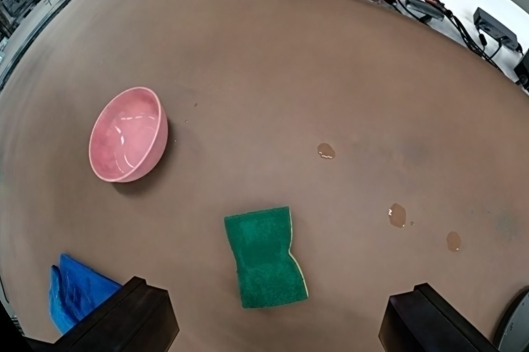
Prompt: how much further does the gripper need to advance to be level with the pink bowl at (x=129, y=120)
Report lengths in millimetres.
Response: Estimated 223 mm.

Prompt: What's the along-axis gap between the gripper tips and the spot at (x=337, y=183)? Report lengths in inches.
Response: 7.5 in along the approach axis.

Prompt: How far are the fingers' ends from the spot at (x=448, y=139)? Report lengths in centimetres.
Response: That's about 31.6 cm.

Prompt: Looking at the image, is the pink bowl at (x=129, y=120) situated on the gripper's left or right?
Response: Left, as far as I can tell.

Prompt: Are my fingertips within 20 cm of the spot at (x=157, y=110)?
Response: No

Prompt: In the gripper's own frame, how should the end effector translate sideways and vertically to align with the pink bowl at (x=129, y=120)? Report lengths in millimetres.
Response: It's 245 mm left and 99 mm up.

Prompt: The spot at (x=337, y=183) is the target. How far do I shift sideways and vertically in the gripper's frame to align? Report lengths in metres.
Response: Shift 0.060 m right and 0.015 m up.

